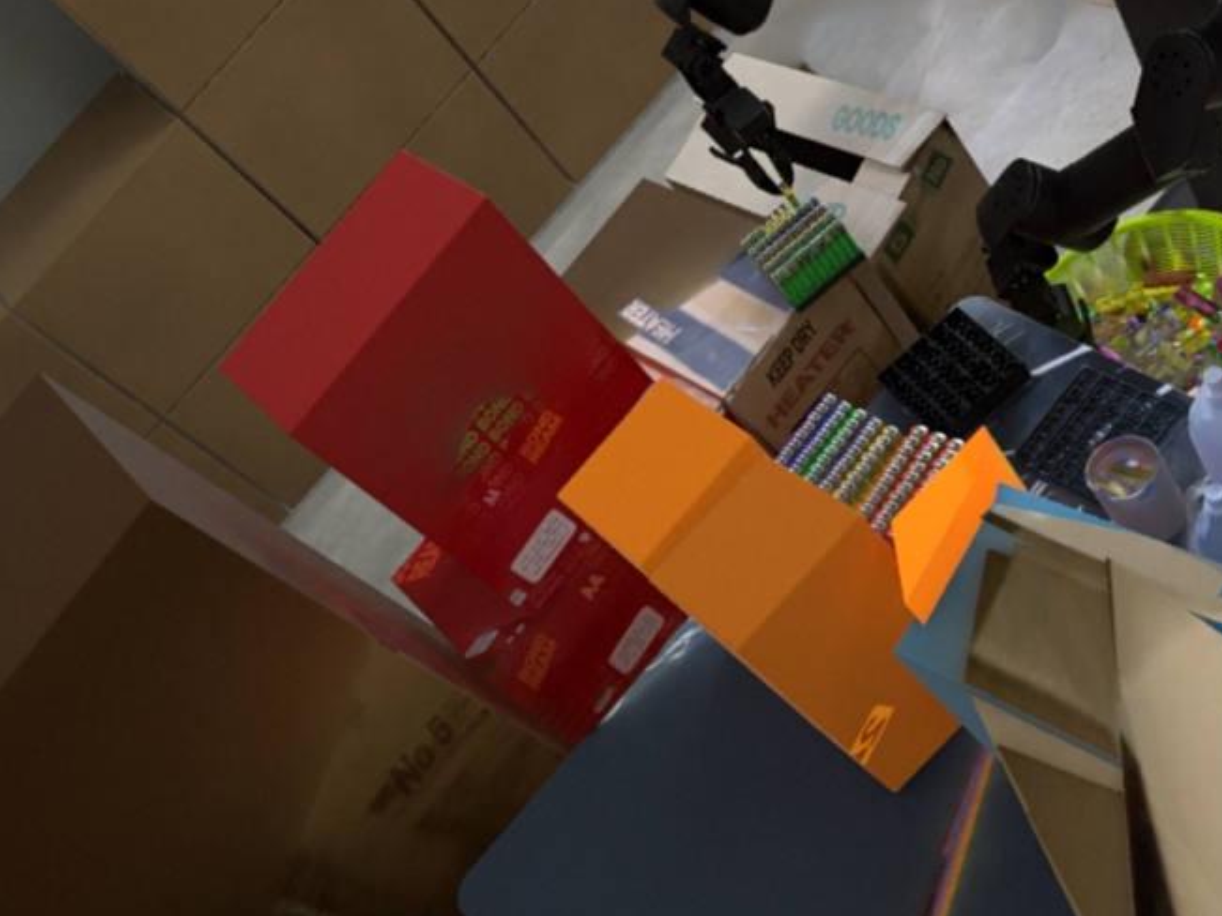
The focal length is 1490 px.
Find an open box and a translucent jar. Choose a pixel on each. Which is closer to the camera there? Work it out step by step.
Open box: pixel (1142, 663), depth ≈ 106.3 cm
Translucent jar: pixel (1125, 472), depth ≈ 136.0 cm
Compare the depths: 106.3 < 136.0
Closer: open box
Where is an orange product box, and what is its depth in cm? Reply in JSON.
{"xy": [836, 639], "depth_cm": 124.3}
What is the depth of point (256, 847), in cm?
197.9
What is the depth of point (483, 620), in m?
2.16
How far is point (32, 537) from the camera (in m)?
1.78
